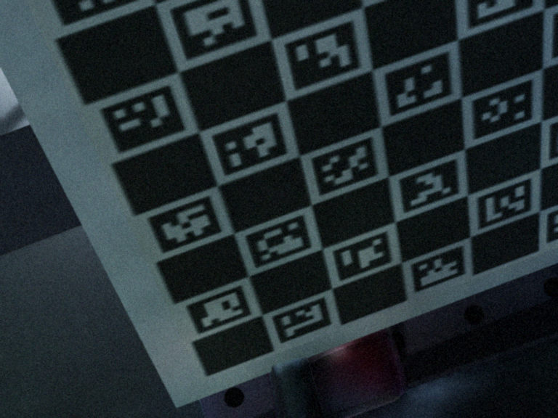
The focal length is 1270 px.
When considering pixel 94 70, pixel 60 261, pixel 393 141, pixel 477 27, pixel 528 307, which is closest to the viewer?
pixel 94 70

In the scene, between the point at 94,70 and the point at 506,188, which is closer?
the point at 94,70

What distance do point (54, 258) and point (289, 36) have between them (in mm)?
175

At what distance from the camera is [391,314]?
36.1cm

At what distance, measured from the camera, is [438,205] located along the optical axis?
1.067 ft

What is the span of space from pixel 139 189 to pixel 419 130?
67mm

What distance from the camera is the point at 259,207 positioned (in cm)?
30.2

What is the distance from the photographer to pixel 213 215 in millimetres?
299

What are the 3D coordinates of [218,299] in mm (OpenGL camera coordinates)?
(-16, -23, -326)

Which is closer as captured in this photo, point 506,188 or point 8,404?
point 506,188

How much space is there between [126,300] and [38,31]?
0.09m

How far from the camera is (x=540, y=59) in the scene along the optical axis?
0.29 meters

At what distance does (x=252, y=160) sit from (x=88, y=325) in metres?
0.14

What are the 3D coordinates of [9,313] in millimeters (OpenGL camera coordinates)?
(-86, -33, -406)

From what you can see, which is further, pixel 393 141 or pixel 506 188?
pixel 506 188

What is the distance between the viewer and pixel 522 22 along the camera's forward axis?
10.98 inches

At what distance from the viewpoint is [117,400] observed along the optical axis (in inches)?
15.58

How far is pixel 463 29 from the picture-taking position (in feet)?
0.90

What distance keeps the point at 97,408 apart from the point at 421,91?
16.6cm

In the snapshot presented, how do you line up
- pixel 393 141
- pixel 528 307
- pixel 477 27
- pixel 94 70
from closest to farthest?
pixel 94 70 → pixel 477 27 → pixel 393 141 → pixel 528 307

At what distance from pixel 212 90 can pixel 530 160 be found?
0.10 m

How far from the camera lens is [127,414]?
39.4 centimetres

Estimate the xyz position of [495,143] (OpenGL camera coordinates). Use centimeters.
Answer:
(5.3, 1.6, -31.2)
